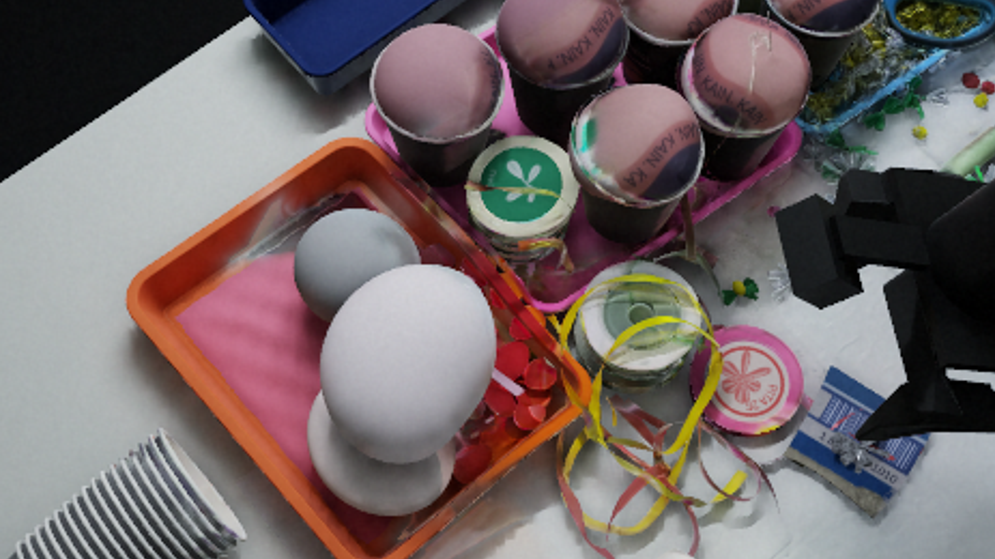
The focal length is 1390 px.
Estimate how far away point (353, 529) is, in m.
0.804
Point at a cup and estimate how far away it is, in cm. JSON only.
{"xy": [428, 87], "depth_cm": 80.5}
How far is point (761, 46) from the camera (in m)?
0.805
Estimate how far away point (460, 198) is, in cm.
89.4
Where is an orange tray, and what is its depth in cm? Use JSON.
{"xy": [220, 252], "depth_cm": 86.8}
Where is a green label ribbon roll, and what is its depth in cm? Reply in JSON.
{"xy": [508, 175], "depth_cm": 84.1}
